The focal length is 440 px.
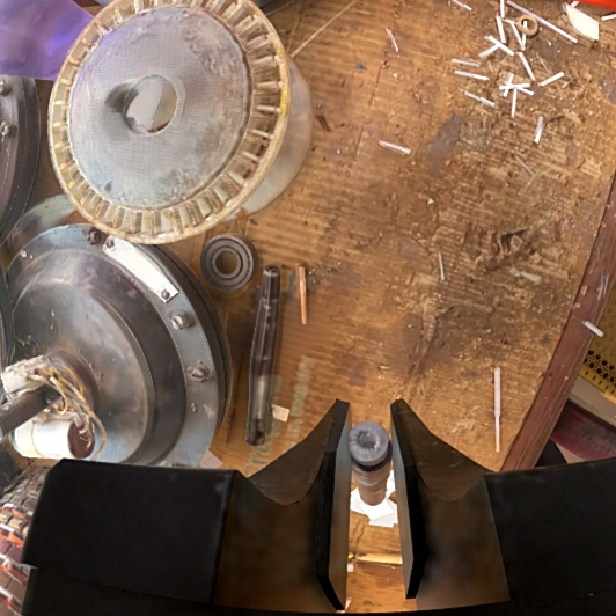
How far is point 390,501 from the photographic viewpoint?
1.010ft

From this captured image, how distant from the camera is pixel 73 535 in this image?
0.104 ft

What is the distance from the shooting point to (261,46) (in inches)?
6.45

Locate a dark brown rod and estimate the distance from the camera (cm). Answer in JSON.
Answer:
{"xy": [272, 293], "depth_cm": 27.0}

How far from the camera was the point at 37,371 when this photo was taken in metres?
0.213

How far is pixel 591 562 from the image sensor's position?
0.081 ft

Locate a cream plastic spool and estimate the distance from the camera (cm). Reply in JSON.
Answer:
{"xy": [210, 70], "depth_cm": 16.9}

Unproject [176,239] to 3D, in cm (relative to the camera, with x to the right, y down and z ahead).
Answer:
(-5.9, -3.1, 19.2)

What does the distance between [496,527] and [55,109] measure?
24.2 centimetres

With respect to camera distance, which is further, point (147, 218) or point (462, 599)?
point (147, 218)

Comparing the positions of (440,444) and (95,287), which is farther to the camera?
(95,287)

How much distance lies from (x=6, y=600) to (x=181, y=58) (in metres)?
0.353

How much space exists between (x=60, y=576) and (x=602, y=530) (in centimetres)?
4.5

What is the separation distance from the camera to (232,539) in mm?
33

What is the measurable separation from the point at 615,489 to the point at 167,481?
3.8 centimetres

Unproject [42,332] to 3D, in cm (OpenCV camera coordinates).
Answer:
(-16.2, 1.5, 23.7)

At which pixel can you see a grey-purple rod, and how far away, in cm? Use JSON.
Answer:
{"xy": [366, 442], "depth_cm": 13.7}

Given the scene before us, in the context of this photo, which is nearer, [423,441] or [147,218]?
[423,441]

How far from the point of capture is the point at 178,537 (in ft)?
0.102

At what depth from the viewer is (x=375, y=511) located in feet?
1.019
